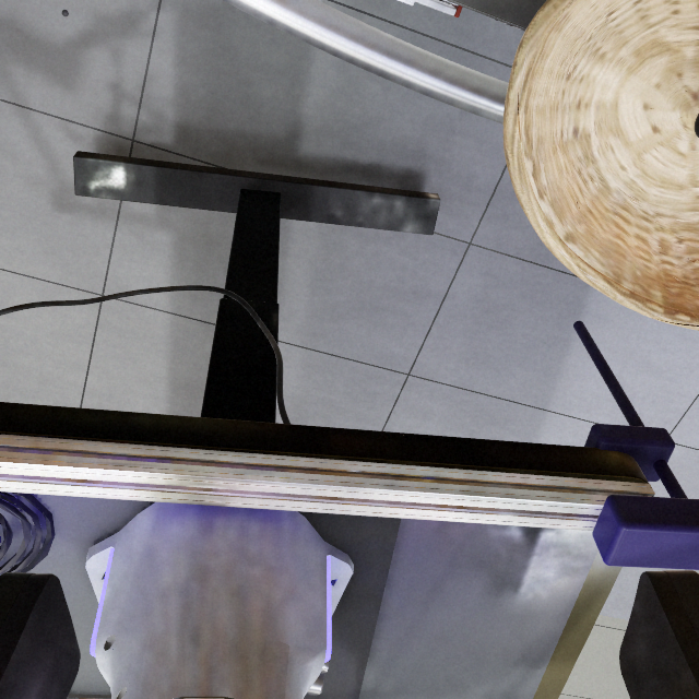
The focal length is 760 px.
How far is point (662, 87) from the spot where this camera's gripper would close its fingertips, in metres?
0.326

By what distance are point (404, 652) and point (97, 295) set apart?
38.40 inches

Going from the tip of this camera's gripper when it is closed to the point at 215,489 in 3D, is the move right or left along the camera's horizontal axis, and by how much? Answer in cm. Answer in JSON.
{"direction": "left", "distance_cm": 8.4}

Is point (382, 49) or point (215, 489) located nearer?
point (382, 49)

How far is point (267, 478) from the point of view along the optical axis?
1.553 ft

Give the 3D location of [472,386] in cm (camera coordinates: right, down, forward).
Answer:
(24.9, 7.4, 153.4)

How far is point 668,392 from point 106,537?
1.336 m

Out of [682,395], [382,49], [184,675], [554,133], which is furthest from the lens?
[682,395]

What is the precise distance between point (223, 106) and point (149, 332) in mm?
453

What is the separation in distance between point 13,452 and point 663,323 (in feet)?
4.293

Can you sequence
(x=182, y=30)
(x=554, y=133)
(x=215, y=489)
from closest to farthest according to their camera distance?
(x=554, y=133), (x=215, y=489), (x=182, y=30)

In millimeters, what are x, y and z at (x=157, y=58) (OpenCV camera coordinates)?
(-294, -446, 1160)

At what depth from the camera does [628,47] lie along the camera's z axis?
0.350m

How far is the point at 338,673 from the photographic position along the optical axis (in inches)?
24.36

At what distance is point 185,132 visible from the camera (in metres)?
1.224

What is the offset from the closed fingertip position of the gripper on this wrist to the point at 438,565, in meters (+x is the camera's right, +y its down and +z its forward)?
(0.067, 0.127, 0.434)

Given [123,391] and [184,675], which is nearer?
[184,675]

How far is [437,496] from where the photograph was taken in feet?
1.601

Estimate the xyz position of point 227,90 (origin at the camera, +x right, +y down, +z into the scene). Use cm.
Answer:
(-19.2, -40.8, 119.1)

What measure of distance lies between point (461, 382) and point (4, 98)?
3.134ft

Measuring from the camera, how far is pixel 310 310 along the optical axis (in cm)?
141.7

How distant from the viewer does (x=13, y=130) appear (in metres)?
1.207

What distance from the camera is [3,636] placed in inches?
3.87

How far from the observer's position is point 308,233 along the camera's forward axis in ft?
4.368

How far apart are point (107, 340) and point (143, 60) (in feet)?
1.713

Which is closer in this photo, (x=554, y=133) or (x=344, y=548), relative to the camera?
(x=554, y=133)

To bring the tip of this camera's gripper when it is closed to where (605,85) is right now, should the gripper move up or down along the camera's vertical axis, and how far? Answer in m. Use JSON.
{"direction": "up", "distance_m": 0.159}
